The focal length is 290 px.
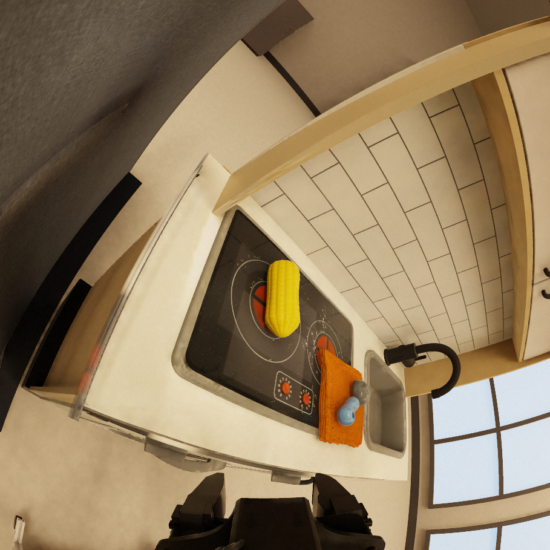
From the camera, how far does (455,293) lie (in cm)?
41.5

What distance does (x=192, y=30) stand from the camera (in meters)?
0.287

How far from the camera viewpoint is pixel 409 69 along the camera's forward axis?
0.200m

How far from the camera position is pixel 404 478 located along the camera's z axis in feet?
1.520

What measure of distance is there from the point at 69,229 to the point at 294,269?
2.019ft

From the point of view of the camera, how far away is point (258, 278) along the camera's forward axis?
0.290 meters

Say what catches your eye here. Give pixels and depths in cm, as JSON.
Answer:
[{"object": "yellow corn", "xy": [281, 295], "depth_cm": 26.6}]

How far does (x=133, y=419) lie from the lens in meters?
0.147

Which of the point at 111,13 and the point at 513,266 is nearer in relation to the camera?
the point at 111,13

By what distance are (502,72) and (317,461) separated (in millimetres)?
402

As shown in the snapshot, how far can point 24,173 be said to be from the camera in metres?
0.184

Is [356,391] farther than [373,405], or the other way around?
[373,405]

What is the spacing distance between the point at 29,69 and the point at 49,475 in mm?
845

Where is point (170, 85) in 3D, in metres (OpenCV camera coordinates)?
(-0.207, -0.388, 0.477)

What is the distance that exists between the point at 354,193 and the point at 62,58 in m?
0.308

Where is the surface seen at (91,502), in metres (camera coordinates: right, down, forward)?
(-0.495, 0.616, 0.498)

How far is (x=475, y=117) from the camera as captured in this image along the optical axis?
0.215 m

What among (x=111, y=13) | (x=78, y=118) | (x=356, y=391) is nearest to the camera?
(x=111, y=13)
